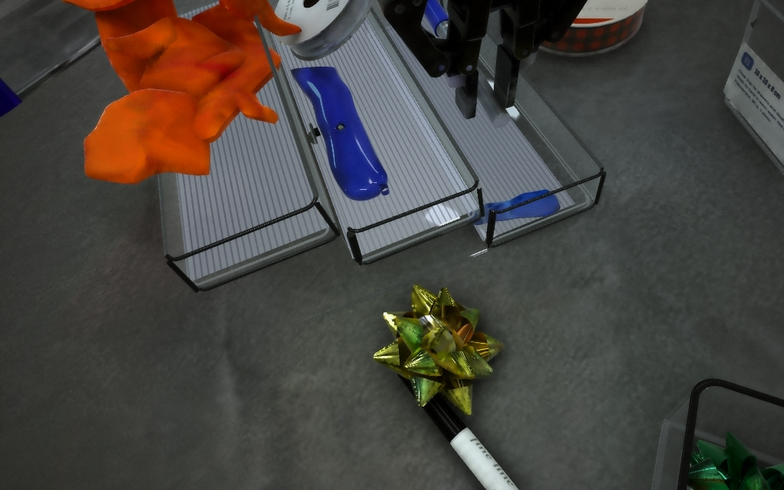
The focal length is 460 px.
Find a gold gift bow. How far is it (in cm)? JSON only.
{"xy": [425, 358], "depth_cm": 21.7}
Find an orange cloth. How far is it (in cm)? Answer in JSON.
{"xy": [161, 47], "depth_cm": 25.3}
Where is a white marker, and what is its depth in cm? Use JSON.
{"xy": [475, 458], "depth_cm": 21.8}
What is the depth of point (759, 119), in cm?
28.3
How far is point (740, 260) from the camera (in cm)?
25.8
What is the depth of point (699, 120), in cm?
31.4
